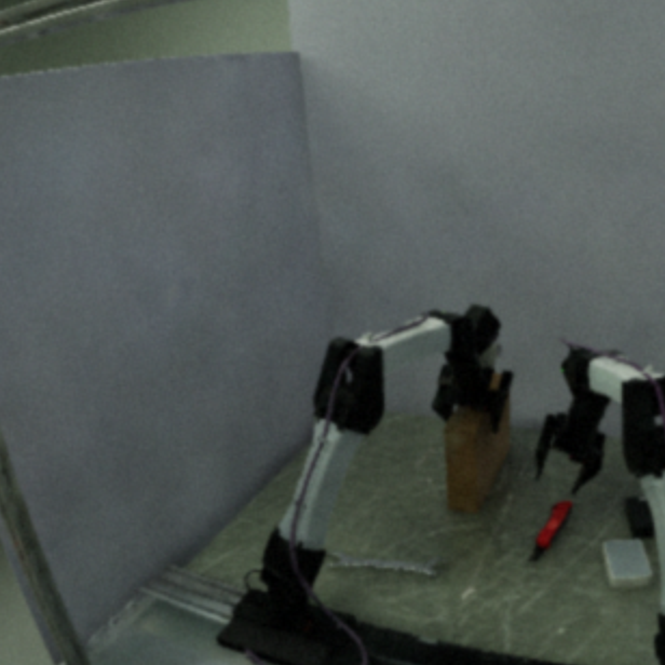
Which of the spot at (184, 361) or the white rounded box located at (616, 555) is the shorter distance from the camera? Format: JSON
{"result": "white rounded box located at (616, 555)"}

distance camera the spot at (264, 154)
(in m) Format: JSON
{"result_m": 1.45}

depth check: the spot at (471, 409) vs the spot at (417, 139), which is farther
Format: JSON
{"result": "spot at (417, 139)"}

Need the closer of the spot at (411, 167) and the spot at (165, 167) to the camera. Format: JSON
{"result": "spot at (165, 167)"}

